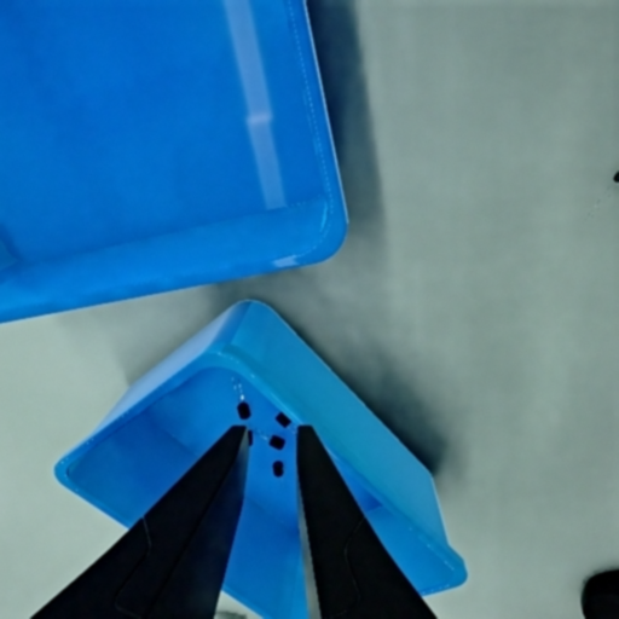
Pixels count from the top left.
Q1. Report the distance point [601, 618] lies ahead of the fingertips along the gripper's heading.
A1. 39 millimeters

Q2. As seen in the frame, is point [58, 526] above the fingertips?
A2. no

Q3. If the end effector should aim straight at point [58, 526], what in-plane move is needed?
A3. 188 millimeters left, 218 millimeters down

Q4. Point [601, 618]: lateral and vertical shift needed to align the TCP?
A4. 203 millimeters right, 221 millimeters down

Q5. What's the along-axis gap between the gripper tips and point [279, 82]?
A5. 86 millimeters

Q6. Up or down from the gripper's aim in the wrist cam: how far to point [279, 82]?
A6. 83 millimeters up

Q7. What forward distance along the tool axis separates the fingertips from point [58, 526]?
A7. 98 millimeters

